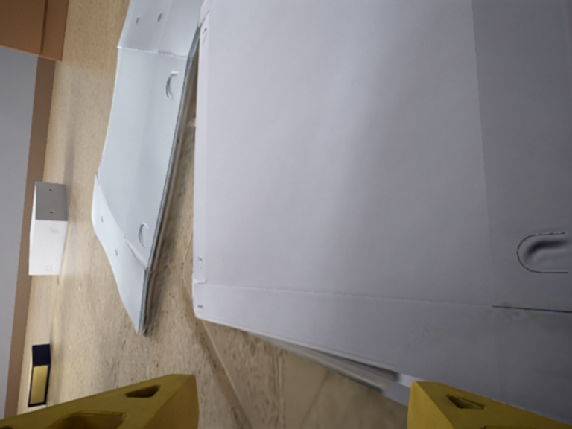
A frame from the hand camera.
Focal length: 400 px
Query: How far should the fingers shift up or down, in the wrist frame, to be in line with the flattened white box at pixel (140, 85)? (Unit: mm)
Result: Up by 56 mm.
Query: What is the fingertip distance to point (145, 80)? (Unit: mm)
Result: 412 mm.
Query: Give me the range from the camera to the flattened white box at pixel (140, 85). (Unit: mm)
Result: 442 mm.
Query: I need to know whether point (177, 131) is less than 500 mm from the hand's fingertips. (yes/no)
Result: Yes.
